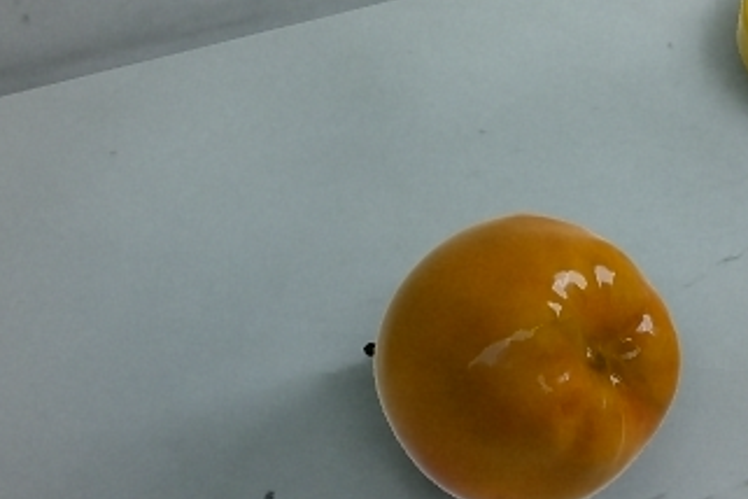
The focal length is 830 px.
Determine whether the orange fruit is narrower than 4.3cm. Return JSON.

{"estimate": false}

